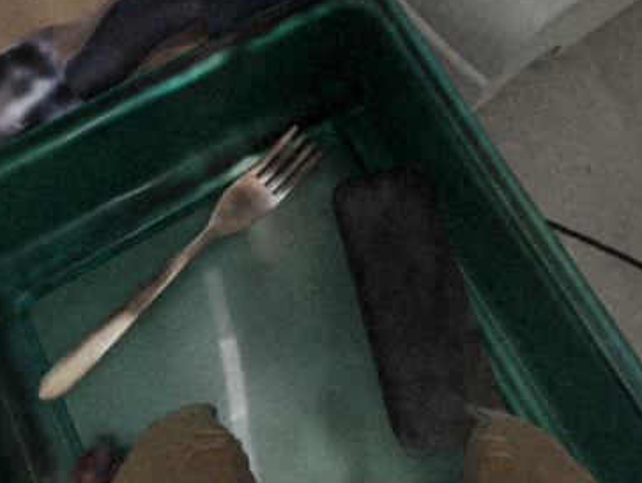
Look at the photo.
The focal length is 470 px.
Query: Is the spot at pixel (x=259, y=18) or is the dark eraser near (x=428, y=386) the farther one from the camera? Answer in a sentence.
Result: It would be the dark eraser near (x=428, y=386).
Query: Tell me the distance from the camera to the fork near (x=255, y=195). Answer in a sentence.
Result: Its depth is about 25.5 cm.
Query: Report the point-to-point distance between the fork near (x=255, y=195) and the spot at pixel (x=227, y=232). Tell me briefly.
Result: Approximately 2.5 cm.
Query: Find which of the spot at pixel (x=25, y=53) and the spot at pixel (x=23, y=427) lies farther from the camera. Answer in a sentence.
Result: The spot at pixel (x=23, y=427) is deeper.
